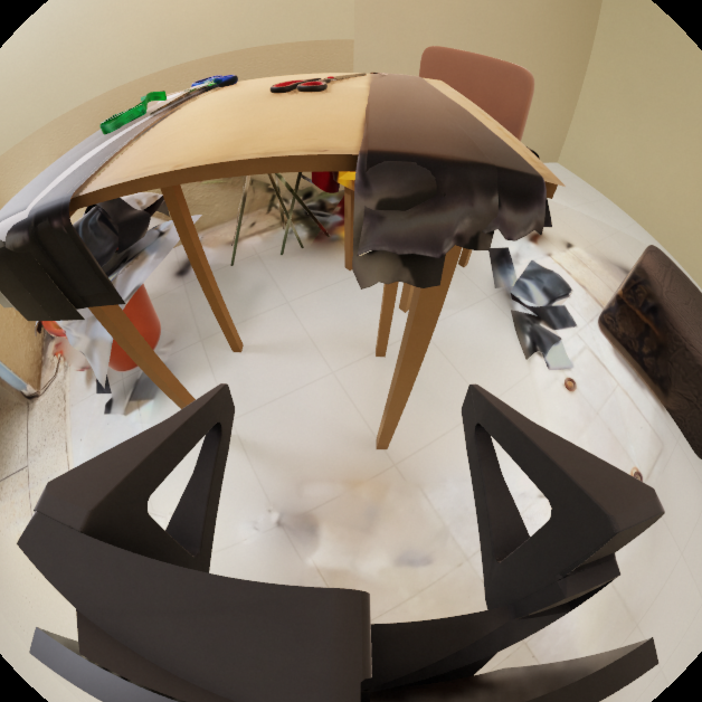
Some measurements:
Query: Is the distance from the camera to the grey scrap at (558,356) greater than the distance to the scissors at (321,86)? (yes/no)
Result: Yes.
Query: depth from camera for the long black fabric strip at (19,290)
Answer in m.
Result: 0.236 meters.
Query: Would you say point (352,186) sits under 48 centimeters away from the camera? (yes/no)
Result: No.
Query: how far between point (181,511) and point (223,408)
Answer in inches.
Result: 1.6 inches.
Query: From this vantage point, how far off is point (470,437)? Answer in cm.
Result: 10.7 centimeters.
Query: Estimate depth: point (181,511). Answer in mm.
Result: 88 millimeters.
